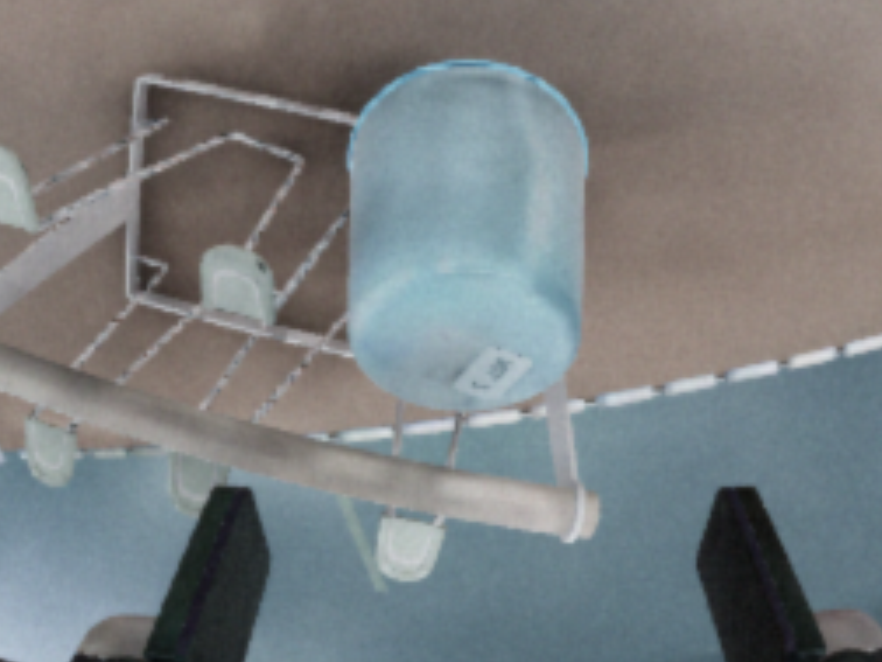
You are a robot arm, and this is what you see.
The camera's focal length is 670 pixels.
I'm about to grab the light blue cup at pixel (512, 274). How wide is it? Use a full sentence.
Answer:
Side to side, the width of the light blue cup at pixel (512, 274) is about 2.8in.
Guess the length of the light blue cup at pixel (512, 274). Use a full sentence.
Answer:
End to end, the light blue cup at pixel (512, 274) spans about 4.6in.
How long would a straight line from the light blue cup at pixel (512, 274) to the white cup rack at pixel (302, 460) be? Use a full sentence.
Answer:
The distance separating the light blue cup at pixel (512, 274) and the white cup rack at pixel (302, 460) is roughly 3.2in.
